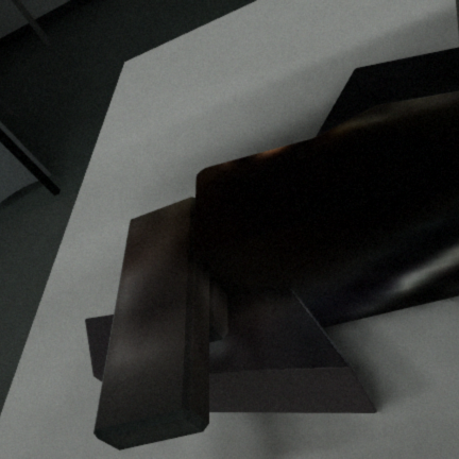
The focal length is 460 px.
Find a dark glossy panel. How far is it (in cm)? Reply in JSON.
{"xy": [310, 208], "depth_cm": 23.7}
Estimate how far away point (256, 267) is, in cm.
26.1
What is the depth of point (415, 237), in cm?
24.4
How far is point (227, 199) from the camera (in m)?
0.27
